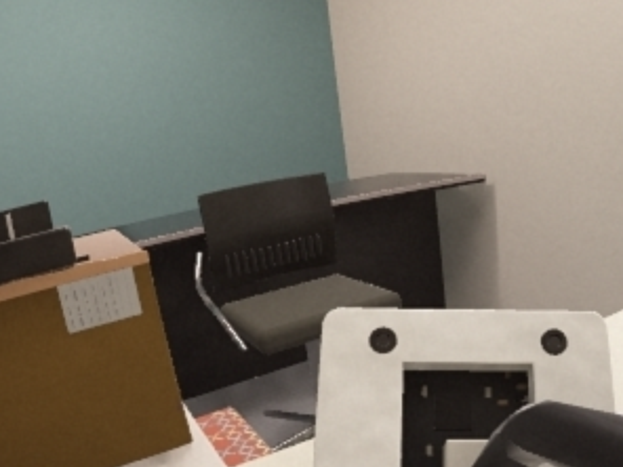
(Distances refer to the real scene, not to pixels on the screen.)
> Tell me the distance between the point at (89, 291) and the point at (415, 436).
Somewhere around 50.8 centimeters.
> Checking: how far is the point at (329, 428) from my camera right now?
Maybe 8.2 centimeters.
> Depth to the point at (603, 425), please.
3.7 centimeters, roughly.
> Measure the point at (228, 316) to the point at (17, 249), straight line.
The distance is about 126.3 centimeters.
